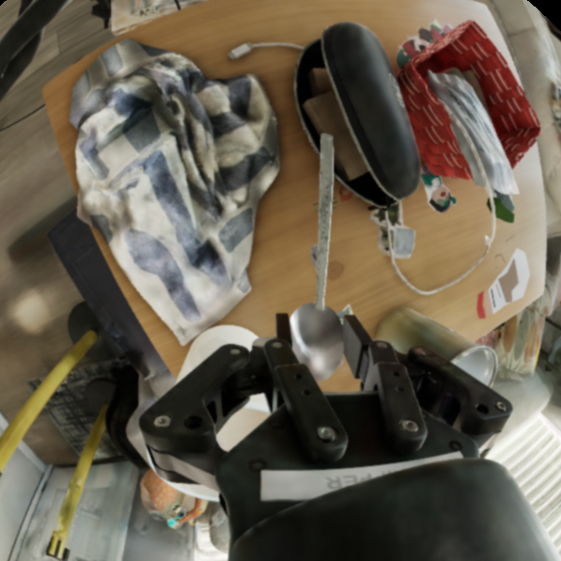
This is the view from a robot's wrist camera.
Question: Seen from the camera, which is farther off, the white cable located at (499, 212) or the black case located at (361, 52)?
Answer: It's the white cable.

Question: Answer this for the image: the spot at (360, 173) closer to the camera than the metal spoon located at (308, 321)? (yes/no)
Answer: no

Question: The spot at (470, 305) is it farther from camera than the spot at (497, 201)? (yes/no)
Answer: yes

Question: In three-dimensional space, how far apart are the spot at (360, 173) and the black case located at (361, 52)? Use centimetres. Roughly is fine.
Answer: The distance is about 10 centimetres.

